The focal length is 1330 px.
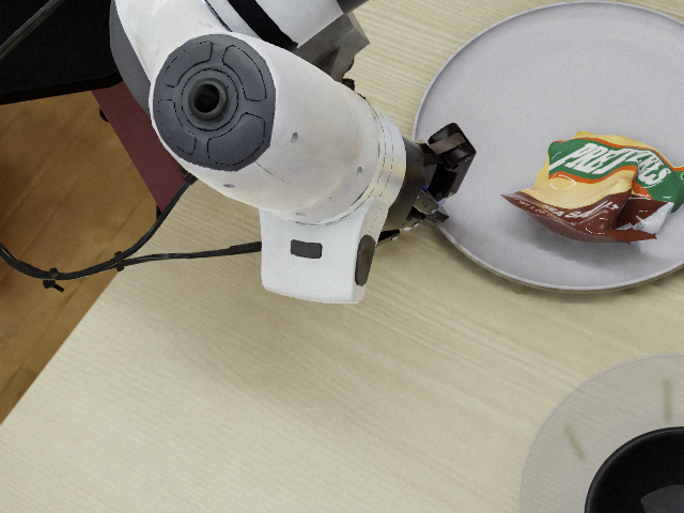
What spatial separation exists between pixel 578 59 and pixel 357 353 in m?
0.303

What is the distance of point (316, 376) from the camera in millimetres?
972

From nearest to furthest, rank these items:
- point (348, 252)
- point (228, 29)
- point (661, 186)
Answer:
point (228, 29)
point (348, 252)
point (661, 186)

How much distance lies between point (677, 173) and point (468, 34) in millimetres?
227

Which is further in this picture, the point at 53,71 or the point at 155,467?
the point at 53,71

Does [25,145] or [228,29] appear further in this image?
[25,145]

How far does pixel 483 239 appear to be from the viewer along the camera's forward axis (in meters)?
0.995

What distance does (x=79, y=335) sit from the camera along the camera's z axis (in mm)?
1029

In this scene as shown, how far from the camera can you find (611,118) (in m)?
1.027

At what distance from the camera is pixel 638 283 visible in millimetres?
944

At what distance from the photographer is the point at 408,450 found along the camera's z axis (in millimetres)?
929

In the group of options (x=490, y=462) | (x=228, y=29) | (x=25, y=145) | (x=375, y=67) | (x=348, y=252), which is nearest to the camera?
(x=228, y=29)

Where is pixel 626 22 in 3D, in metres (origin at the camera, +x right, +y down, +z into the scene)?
(0.229, -0.188, 1.067)

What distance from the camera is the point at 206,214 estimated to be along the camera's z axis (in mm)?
1065

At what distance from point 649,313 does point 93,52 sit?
523 millimetres

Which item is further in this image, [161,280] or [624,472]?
[161,280]

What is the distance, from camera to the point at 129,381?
999 millimetres

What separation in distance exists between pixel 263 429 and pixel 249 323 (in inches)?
3.50

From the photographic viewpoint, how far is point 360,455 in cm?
93.3

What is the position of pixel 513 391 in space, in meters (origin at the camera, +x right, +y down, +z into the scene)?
(0.121, 0.095, 0.936)

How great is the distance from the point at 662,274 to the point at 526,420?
0.143 m

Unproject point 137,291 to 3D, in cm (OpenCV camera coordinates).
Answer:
(-16.0, 2.7, 103.9)

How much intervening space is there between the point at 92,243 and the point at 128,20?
1.245m
